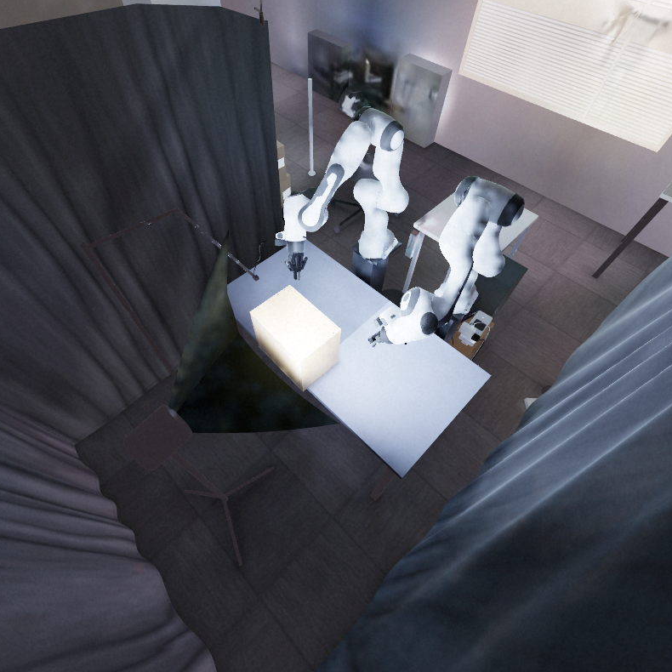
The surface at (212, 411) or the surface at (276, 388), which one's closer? The surface at (212, 411)
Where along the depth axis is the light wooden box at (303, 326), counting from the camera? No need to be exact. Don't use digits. One hundred forty-one centimetres
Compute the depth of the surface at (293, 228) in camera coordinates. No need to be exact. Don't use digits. One hundred fifty-one centimetres
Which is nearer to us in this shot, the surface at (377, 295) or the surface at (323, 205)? The surface at (323, 205)
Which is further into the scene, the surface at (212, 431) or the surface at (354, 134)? The surface at (354, 134)
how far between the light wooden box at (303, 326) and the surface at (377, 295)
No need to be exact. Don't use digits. Fifty-six centimetres
